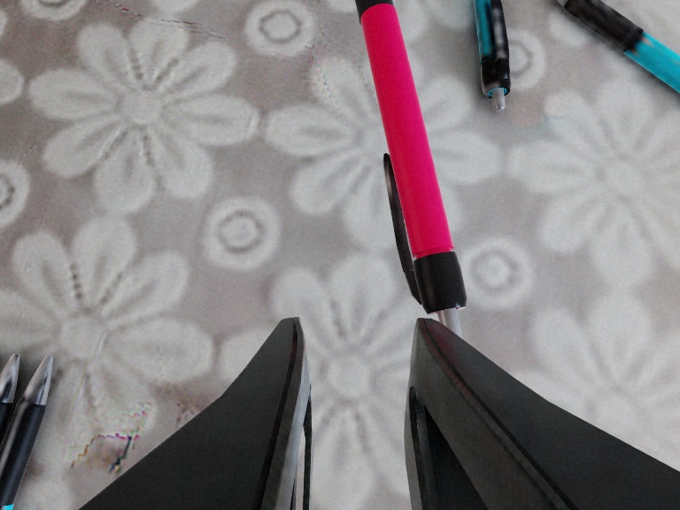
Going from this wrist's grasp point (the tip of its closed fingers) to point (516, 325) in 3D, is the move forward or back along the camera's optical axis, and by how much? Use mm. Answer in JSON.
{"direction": "forward", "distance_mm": 118}

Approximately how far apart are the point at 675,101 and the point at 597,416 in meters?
0.141

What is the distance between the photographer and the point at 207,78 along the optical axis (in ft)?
0.760

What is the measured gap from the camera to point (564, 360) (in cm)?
21.5

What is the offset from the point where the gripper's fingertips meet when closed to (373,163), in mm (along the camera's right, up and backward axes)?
(11, 55, -129)

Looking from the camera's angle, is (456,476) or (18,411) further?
(18,411)

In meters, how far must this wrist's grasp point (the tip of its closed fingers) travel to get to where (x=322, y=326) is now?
0.112

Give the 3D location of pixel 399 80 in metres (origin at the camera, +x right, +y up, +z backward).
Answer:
(0.015, 0.045, -0.143)

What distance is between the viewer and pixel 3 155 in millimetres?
216

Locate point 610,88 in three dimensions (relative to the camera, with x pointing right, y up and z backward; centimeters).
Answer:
(11.7, 7.3, -24.6)

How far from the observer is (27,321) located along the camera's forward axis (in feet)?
0.660

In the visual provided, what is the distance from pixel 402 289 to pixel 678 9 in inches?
7.29

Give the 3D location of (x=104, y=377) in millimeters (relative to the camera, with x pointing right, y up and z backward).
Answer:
(-88, -46, -199)

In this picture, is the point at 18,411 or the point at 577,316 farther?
the point at 577,316

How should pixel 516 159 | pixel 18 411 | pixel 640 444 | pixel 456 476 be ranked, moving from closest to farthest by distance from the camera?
1. pixel 456 476
2. pixel 18 411
3. pixel 640 444
4. pixel 516 159

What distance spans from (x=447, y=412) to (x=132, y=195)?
180 millimetres

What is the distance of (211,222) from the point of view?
21.6cm

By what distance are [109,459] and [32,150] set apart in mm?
127

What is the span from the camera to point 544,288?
0.221m

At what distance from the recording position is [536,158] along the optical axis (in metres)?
0.235

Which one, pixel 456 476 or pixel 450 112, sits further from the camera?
pixel 450 112

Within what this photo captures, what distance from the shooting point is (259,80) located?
23.3 centimetres

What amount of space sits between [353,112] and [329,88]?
15 millimetres

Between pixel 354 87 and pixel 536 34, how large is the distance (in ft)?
0.283

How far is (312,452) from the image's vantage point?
0.093 metres

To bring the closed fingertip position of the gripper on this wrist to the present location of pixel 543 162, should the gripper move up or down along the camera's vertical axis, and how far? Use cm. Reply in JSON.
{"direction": "up", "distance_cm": 5.6}

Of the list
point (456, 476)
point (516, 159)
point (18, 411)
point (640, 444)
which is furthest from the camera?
point (516, 159)
